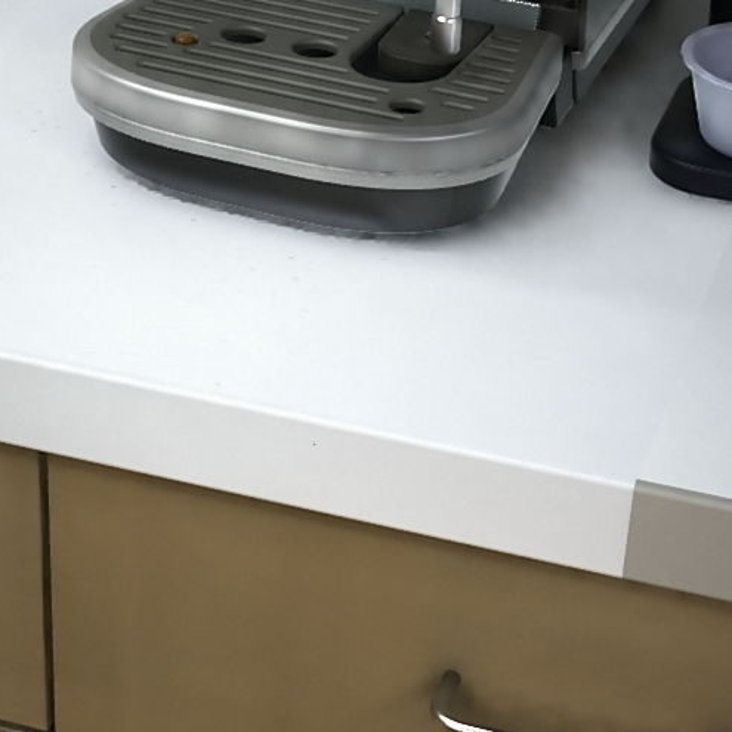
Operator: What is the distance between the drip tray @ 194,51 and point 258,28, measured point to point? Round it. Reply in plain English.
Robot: 0.04m
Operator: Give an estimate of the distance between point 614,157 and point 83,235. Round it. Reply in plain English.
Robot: Around 0.23m.
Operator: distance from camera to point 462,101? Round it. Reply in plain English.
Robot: Somewhere near 0.90m.
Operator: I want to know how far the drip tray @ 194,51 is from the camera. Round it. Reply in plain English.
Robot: Somewhere near 0.93m.
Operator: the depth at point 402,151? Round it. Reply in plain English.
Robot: Roughly 0.87m.
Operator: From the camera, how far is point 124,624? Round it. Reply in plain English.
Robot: Estimated at 0.90m.
